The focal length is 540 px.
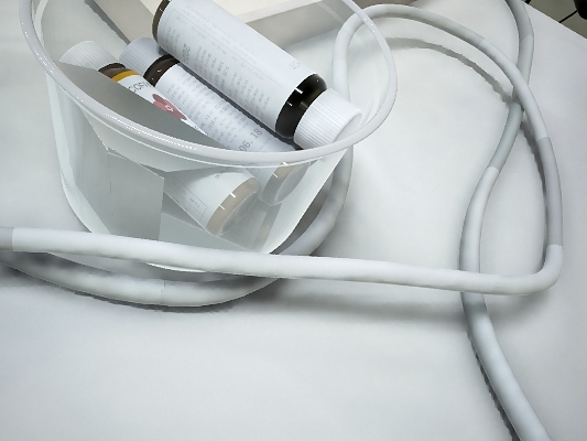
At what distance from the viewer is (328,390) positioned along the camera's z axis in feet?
0.607

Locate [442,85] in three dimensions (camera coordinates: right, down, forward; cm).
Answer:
(9.0, -8.1, 32.9)

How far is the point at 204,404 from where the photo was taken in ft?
0.557

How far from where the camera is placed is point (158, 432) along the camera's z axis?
0.160m

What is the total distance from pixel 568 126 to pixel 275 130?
24.1 cm

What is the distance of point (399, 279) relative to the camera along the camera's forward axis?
18.4 centimetres

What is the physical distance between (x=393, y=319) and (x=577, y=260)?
113 millimetres

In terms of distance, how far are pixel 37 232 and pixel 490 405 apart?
0.167m

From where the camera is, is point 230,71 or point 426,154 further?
point 426,154

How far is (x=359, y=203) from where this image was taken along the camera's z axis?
0.805 ft

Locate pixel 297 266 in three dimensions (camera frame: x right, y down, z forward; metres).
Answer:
(0.001, 0.015, 0.176)

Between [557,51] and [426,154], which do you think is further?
[557,51]

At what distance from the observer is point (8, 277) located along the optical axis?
176mm

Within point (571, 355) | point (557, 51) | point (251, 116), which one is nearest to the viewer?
point (251, 116)

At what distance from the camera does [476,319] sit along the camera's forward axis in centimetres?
21.3

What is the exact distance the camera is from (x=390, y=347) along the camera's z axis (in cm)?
20.3

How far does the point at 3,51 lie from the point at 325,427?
0.210 meters
